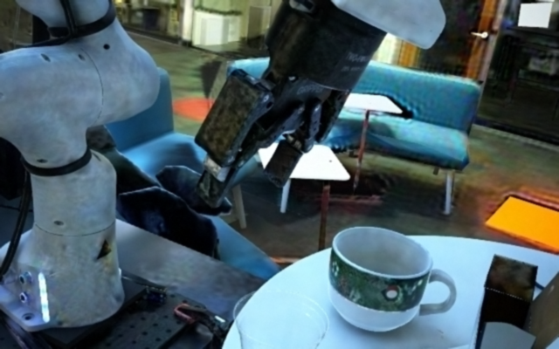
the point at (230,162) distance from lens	14.8 inches.
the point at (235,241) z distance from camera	82.8 inches.
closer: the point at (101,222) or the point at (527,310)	The point at (527,310).
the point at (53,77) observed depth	26.1 inches.
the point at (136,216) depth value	68.9 inches.
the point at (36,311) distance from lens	32.0 inches.
